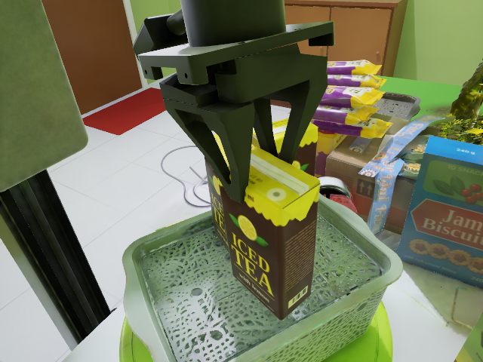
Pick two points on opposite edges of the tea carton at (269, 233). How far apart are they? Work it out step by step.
Real span ≈ 7.1 cm
Endpoints: (225, 230), (316, 237)
Span in pixels = √((316 − 225)² + (237 − 230)²) = 91 px
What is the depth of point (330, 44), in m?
0.209
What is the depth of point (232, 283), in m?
0.345
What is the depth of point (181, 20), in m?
0.228
